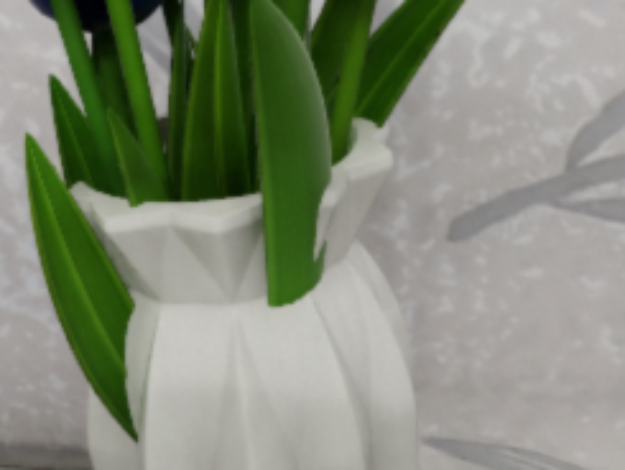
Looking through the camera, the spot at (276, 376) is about 16 centimeters away.
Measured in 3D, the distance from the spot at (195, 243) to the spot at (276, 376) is 3 centimeters.
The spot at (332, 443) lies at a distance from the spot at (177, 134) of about 7 centimeters.
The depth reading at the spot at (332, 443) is 16 centimeters.
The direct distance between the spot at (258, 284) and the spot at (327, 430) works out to 3 centimeters.
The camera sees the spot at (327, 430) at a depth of 16 centimeters.
